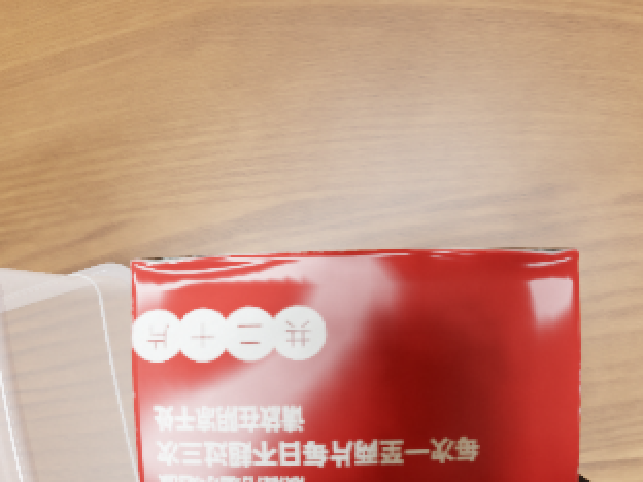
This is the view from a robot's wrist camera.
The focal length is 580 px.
- The spot at [209, 480] or the spot at [56, 42]: which one is nearer the camera?
= spot at [209, 480]
- Say the depth of the spot at [271, 159]. Answer in metres. Digits only.
= 0.252
- Compute the depth of the spot at [312, 320] in camera coordinates. Answer in metres. Digits only.
= 0.087
- quick check: the spot at [481, 101] or the spot at [293, 332] closer to cam?
= spot at [293, 332]
- What's the distance from my viewpoint to the spot at [211, 85]? Answer in metres. Digits only.
= 0.261
- In the actual world, the spot at [481, 101] is how far from the spot at [293, 332]? Answer in metres. Digits only.
= 0.195
